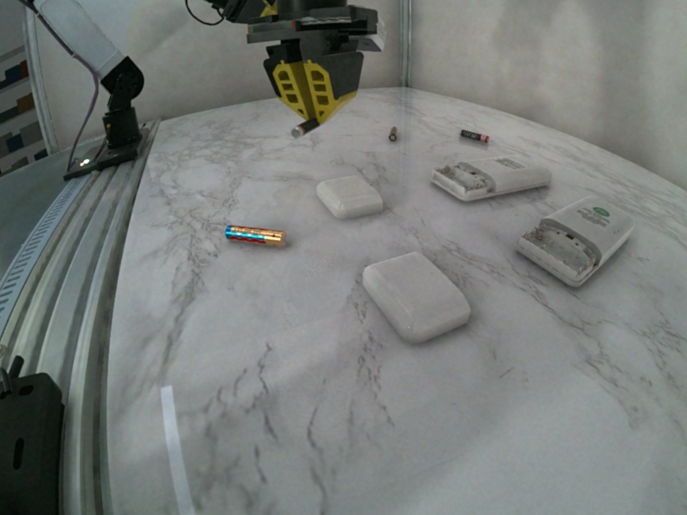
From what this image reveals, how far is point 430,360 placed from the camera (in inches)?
5.55

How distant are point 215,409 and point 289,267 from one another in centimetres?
9.8

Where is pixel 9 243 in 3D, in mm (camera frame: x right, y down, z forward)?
(-372, -15, 245)

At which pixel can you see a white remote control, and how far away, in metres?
(574, 226), 0.194 metres

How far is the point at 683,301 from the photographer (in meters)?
0.151

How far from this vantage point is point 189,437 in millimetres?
110

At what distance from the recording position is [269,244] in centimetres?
21.6

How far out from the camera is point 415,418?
0.118 meters

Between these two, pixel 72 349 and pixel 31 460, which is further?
pixel 72 349

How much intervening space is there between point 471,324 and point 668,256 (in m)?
0.221

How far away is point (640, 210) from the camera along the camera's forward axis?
26.2 cm

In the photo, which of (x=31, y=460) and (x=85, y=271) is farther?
(x=85, y=271)

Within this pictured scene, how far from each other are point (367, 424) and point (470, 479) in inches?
1.75

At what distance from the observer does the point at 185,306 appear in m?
0.172

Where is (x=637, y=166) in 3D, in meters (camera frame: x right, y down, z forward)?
(0.489, -0.151, 0.396)

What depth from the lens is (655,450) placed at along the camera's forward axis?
0.083m

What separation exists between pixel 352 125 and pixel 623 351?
459mm

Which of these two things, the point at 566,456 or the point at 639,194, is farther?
the point at 639,194
